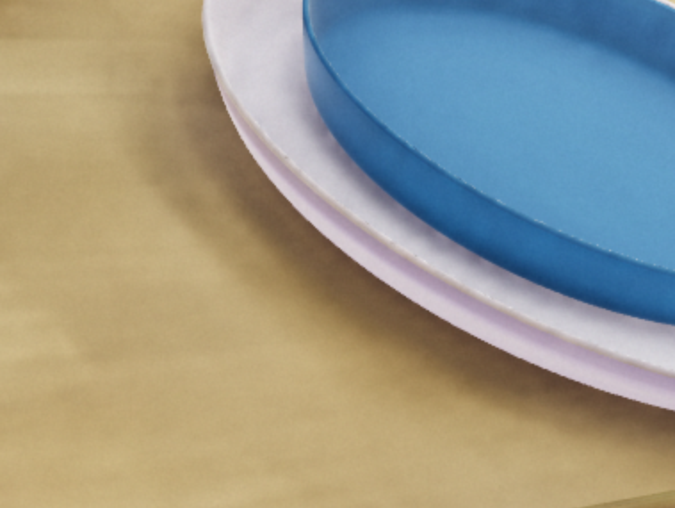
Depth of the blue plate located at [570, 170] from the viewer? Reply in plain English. I'd say 571 millimetres.
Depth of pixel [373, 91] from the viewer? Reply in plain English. I'd say 571 millimetres.
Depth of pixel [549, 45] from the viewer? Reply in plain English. I'd say 642 millimetres.
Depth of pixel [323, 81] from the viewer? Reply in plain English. I'd say 532 millimetres.
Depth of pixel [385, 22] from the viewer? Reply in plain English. I'd say 614 millimetres.
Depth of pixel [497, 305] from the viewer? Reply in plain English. I'd say 457 millimetres.
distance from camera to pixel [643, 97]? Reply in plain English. Its depth is about 633 millimetres.
